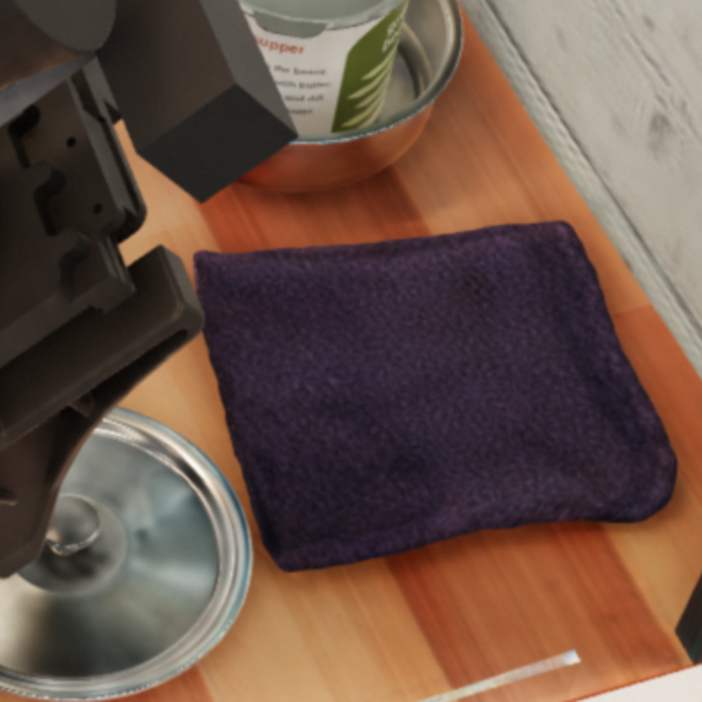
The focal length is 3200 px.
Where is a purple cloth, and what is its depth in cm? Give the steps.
Pixel: (362, 422)
Opposite edges: (225, 414), (625, 355)
Size in the image = sqrt((625 - 225)**2 + (414 - 355)**2) = 404 px
Actual size ~ 11.2 cm
Depth = focal length * actual size / size in the image = 3200 * 11.2 / 404 = 88.7 cm
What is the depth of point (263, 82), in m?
0.651
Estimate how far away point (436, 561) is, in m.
0.829
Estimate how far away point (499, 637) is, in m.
0.815
